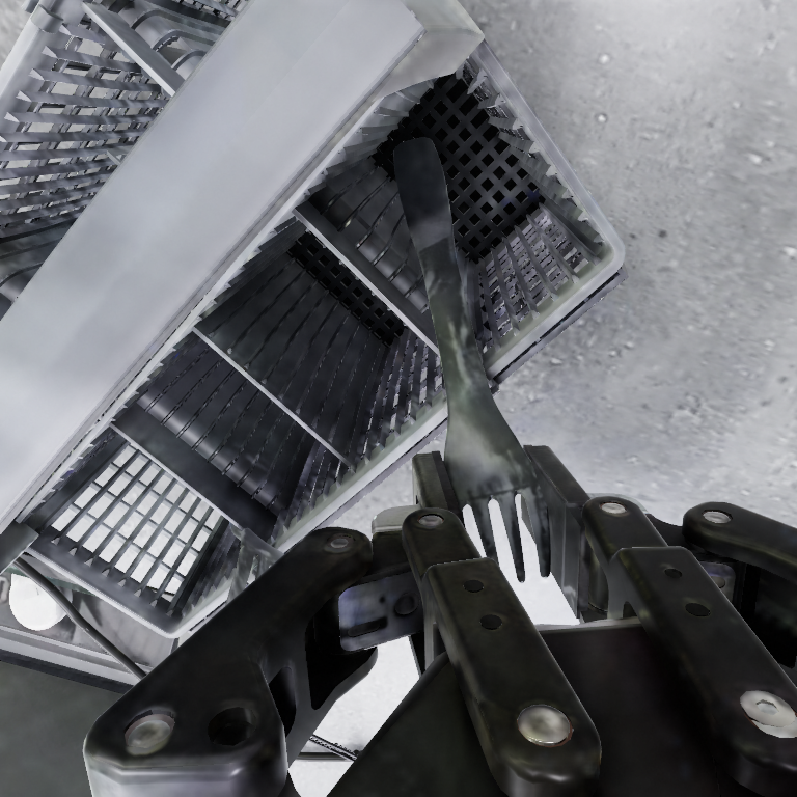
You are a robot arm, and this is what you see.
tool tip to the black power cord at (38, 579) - 33.9cm
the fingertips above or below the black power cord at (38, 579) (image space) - above
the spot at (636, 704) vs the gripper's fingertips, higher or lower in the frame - lower
